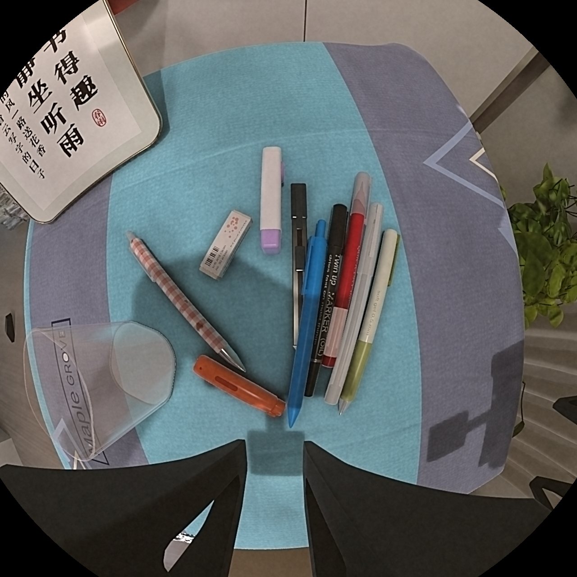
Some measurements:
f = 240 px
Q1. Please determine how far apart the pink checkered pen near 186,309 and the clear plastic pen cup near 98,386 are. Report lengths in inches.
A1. Roughly 3.4 inches.

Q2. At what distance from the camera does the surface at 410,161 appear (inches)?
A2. Maybe 7.0 inches.

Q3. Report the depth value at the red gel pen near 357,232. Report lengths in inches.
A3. Maybe 6.4 inches.

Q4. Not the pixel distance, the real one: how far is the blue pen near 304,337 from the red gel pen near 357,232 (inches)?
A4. They're about 3.2 inches apart.

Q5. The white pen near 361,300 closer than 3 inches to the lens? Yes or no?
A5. No

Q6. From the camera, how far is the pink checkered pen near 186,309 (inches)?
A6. About 6.2 inches.

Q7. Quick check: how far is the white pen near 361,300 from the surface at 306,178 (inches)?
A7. About 4.1 inches.

